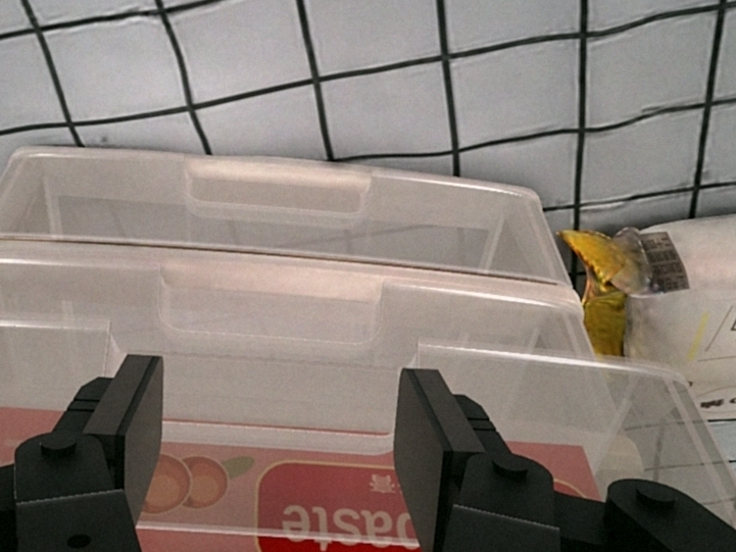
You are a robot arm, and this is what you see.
Measured from the camera, the closer of the point at <566, 241> and the point at <407, 457> is the point at <407, 457>.
A string stretched from the point at <376, 281> to the point at <566, 241> would measure 111 mm.
From where the picture was taken, the point at <672, 41> is about 285 mm away.
Measured from the camera, the point at <376, 281> is 261 mm away.
The point at <399, 454> sits 155 mm from the camera.
The camera is separated from the point at <135, 74> by 276 mm.
From the viewpoint of this photo, the point at <700, 272> is 301 mm away.
